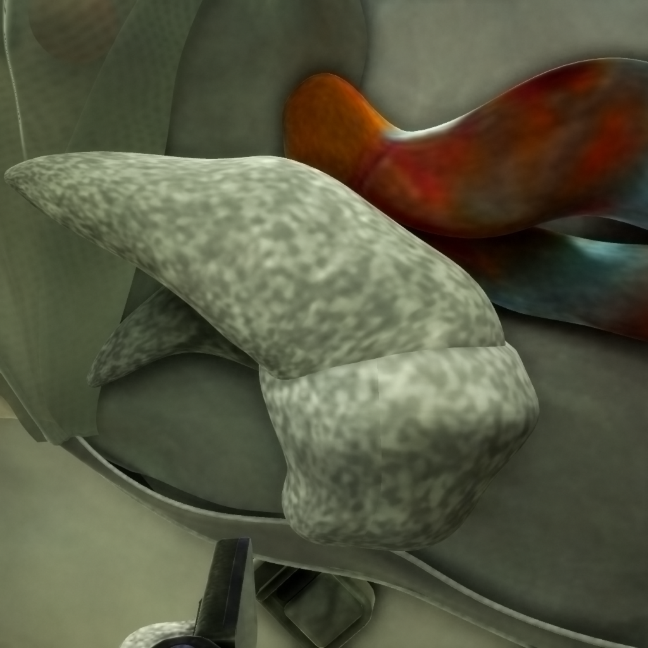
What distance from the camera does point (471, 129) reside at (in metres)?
0.207

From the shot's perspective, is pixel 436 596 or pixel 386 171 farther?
pixel 436 596

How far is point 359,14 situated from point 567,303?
10.7cm

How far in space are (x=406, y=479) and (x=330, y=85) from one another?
120 millimetres

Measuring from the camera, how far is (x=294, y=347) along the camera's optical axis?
0.649 ft

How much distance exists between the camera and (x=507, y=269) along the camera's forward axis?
0.750ft

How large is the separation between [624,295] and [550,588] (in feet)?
0.432

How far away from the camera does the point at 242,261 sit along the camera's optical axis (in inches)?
7.88

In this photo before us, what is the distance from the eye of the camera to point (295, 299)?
0.643 feet

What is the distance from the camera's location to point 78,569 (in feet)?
1.210

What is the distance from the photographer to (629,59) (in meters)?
0.212

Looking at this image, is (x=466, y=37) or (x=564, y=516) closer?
(x=466, y=37)

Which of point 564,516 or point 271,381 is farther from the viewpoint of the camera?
point 564,516

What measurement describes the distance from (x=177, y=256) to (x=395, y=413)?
72 mm

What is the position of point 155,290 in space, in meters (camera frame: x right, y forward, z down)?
(-0.056, 0.257, -0.011)

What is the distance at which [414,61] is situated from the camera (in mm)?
241

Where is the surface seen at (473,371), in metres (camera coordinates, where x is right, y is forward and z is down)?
(0.037, 0.190, 0.012)

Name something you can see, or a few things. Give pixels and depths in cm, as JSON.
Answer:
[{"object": "grey mottled cloth", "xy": [355, 300], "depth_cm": 19.4}]
